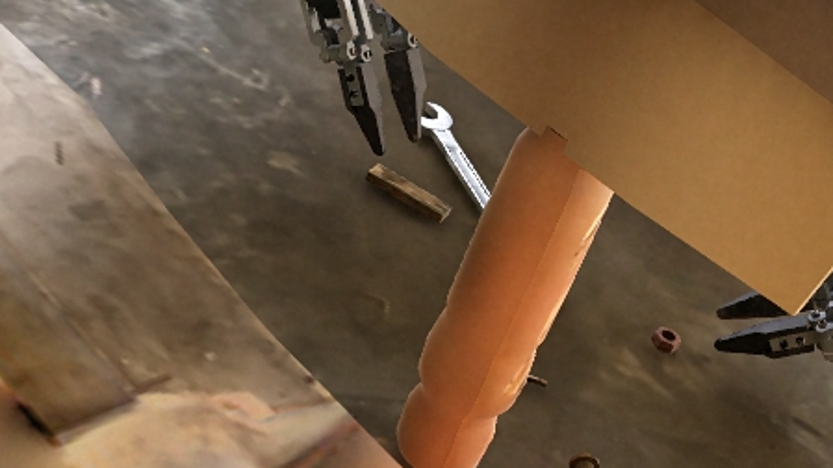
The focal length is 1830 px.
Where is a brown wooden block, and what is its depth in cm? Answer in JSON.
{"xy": [407, 188], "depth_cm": 118.5}
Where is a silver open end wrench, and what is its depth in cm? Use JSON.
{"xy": [472, 186], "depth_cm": 121.9}
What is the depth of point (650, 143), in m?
0.840
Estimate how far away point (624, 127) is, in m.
0.847
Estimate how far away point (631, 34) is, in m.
0.836
